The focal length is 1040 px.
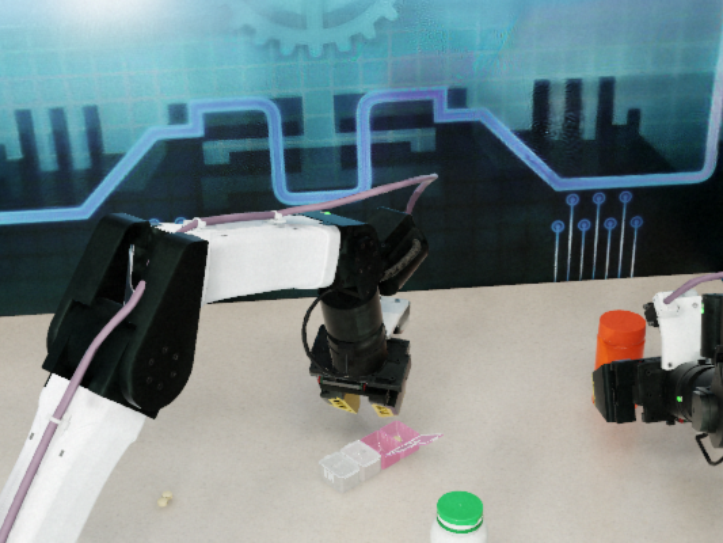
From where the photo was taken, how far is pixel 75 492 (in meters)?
0.71

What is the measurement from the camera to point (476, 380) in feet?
4.12

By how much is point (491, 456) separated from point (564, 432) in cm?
9.6

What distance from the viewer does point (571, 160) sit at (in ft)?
4.61

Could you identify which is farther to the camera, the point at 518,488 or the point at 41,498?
the point at 518,488

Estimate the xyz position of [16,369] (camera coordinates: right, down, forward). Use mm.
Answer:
(-438, 125, 1307)

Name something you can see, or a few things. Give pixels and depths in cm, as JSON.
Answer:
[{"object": "plastic pill container", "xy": [381, 447], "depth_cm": 113.6}]

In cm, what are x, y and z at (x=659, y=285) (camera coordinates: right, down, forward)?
(41.8, 2.0, 146.2)

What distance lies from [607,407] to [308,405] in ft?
1.15

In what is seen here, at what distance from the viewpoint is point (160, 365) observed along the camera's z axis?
0.73 m

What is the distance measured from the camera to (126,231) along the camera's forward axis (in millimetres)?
775

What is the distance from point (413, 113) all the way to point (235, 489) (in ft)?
1.81

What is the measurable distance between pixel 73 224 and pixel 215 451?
422 mm

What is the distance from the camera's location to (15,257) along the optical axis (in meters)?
1.40

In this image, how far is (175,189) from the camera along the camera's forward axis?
54.17 inches

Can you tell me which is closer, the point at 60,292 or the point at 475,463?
the point at 475,463

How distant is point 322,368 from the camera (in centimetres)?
98.2

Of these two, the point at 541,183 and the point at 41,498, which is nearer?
the point at 41,498
